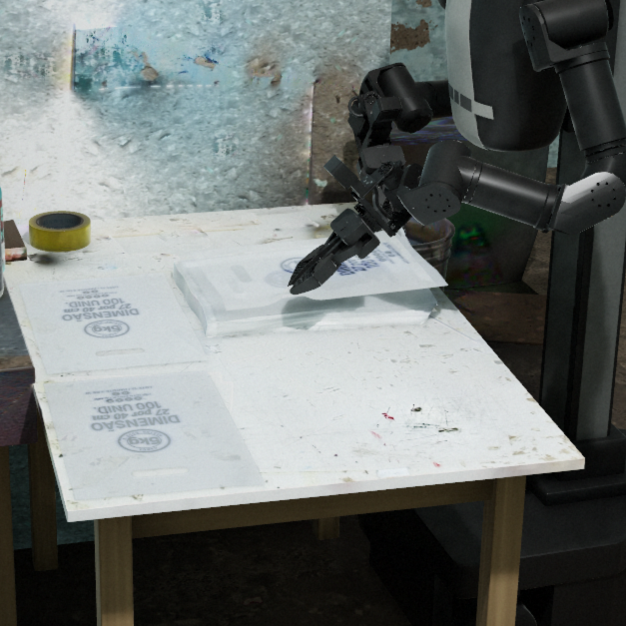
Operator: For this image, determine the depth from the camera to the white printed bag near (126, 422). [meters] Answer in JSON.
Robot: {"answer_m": 2.83}
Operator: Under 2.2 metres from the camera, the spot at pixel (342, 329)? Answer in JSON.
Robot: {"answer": false}
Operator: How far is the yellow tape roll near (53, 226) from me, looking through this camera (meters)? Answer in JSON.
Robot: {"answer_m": 3.60}
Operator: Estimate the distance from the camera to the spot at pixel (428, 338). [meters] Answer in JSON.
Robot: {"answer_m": 3.17}
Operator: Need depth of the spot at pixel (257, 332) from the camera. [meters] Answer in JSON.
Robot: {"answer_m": 3.17}
